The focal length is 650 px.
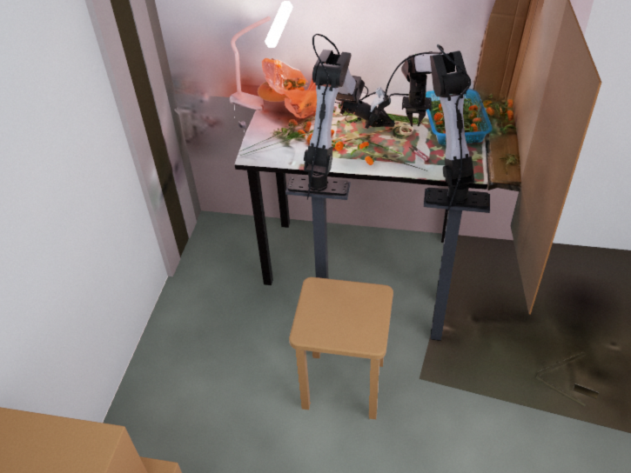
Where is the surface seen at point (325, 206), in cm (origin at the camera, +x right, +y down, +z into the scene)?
(3.3, -10.4, 226.3)

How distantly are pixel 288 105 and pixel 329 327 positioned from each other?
2.747 feet

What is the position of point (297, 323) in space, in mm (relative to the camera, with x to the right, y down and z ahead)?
(-61, 290, 2191)

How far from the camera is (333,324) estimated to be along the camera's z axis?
85.84 inches

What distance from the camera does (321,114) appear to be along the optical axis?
205.5 cm

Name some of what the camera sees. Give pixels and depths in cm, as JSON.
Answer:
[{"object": "orange flowers", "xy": [507, 113], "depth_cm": 238.5}, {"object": "orange plastic bag", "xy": [280, 71], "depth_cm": 244.0}]

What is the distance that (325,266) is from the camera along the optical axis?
2.452 meters

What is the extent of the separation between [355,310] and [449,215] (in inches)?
17.67

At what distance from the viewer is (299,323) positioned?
7.188 feet

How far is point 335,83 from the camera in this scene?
6.629 ft

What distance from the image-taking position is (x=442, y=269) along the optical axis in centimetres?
234.7

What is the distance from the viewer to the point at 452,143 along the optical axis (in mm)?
2018

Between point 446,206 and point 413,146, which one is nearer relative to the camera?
point 446,206

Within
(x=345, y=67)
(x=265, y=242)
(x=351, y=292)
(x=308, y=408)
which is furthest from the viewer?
(x=265, y=242)

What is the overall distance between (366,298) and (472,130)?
0.706 m

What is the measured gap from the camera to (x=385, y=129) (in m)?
2.425

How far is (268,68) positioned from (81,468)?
4.976ft

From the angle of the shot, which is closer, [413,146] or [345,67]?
[345,67]
